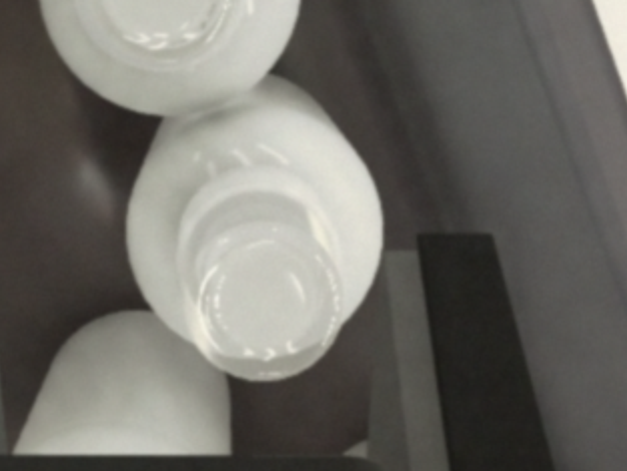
greater camera distance (point <505, 239>, point <611, 261>) = point <505, 239>
greater camera distance (point <621, 469>, point <263, 69>) = point <621, 469>
greater camera distance (point <481, 83>, point <255, 449>) = point <255, 449>
distance point <505, 239> to point <611, 261> (cm) = 6
point <29, 381> depth (from camera) (cm) = 36
